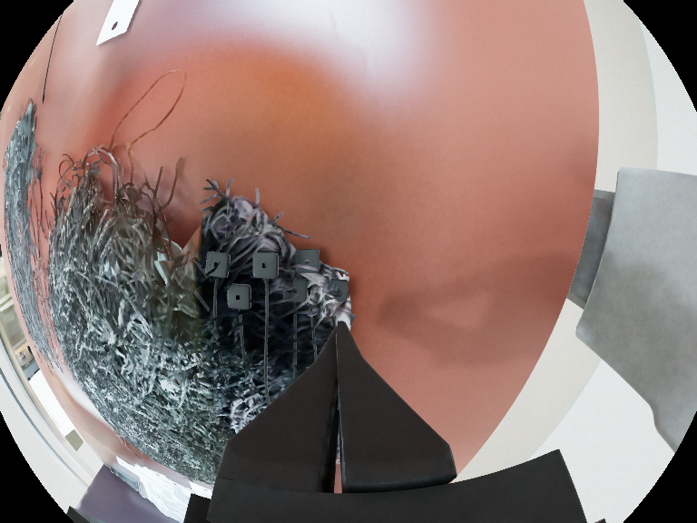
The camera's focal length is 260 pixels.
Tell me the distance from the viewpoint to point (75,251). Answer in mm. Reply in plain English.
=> In this image, the depth of point (75,251) is roughly 98 millimeters.
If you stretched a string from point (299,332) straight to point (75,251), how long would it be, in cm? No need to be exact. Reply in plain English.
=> In the real scene, point (299,332) and point (75,251) are separated by 15 centimeters, point to point.
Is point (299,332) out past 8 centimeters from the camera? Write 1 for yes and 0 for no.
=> 1
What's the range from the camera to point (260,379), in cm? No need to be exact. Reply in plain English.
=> Point (260,379) lies at roughly 11 centimeters from the camera.
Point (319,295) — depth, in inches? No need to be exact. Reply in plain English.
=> The estimated depth of point (319,295) from the camera is 5 inches.
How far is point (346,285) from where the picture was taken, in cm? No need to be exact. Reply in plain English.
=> The distance between the lens and point (346,285) is 12 centimeters.
